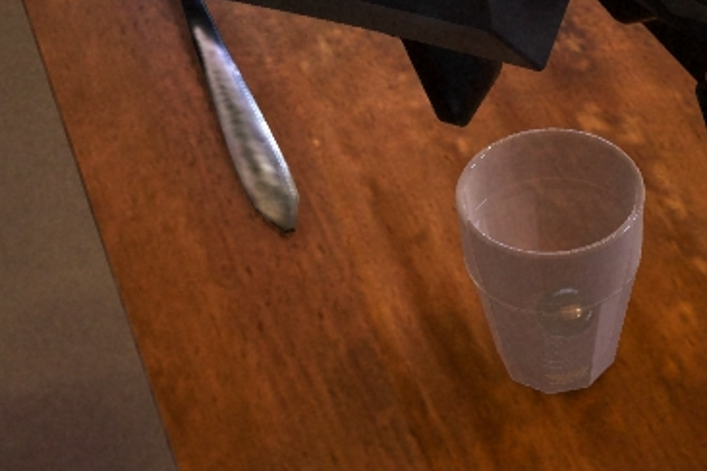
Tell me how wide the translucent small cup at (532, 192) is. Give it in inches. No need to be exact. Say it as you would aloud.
Two inches.
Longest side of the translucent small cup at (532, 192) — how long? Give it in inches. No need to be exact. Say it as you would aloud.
Three inches.
